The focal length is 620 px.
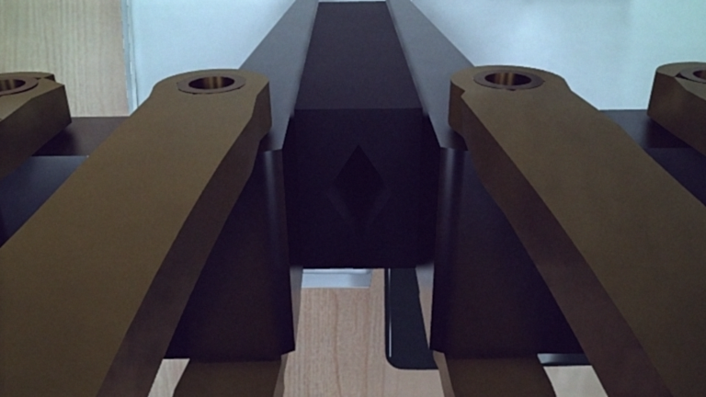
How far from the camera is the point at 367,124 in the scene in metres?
0.065

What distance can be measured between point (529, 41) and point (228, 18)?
64 millimetres

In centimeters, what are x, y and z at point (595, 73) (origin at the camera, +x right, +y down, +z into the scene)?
(5.2, -2.7, 13.2)

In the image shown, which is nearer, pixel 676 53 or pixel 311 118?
pixel 311 118

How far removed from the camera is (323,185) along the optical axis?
6.9 centimetres

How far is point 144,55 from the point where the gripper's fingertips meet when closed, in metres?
0.044

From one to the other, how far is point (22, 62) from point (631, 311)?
0.300m

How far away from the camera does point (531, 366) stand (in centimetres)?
6.1

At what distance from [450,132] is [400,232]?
19 millimetres

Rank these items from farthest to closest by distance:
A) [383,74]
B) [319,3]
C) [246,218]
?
[319,3] > [383,74] > [246,218]

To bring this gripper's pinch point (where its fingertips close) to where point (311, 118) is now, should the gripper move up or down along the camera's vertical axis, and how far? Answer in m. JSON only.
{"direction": "down", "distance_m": 0.021}

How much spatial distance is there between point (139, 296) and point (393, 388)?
0.917ft

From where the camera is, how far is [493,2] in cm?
13.0

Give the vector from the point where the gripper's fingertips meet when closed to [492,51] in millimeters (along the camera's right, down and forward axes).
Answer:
(30, -1, 4)

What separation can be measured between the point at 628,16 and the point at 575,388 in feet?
0.693

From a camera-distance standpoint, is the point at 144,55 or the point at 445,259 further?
the point at 144,55

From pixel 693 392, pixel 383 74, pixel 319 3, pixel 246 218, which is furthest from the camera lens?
pixel 319 3

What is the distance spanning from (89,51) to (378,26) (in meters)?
0.211

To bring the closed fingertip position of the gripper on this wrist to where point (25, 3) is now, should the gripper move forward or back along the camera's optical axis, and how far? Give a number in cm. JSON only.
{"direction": "forward", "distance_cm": 14.2}

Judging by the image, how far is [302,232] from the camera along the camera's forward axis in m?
0.071

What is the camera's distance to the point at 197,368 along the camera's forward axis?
61mm

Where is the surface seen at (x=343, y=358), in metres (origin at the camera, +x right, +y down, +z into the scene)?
(-0.005, 0.075, 0.289)

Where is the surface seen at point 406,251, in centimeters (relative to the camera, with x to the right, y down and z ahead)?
(0.6, 0.6, 7.2)

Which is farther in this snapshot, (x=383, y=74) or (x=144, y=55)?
(x=144, y=55)

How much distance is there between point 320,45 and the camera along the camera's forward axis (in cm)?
9.0

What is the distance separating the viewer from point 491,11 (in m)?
0.130

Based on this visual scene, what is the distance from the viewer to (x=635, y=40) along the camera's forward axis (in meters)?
0.131
